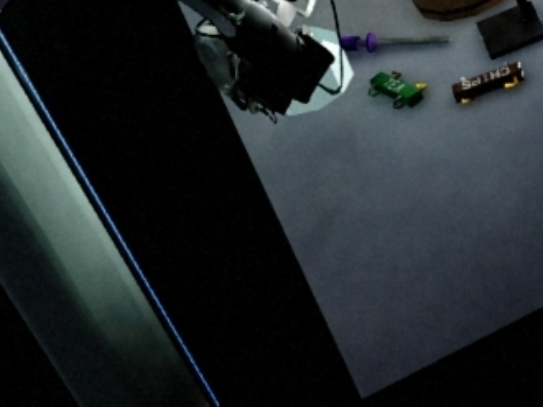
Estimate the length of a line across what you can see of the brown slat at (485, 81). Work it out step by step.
True size ≈ 8.6 cm
Edge pixels: (452, 93), (521, 69)
Size in pixels = √((521 − 452)² + (93 − 69)²) = 73 px
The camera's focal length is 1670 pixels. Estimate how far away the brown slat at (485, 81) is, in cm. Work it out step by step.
Distance from the camera = focal length × true size / size in pixels = 1670 × 8.6 / 73 = 196.7 cm
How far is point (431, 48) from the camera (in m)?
2.118
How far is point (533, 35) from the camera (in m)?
2.029
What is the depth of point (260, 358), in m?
2.574
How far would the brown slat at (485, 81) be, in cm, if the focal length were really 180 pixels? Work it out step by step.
Distance from the camera = focal length × true size / size in pixels = 180 × 8.6 / 73 = 21.2 cm
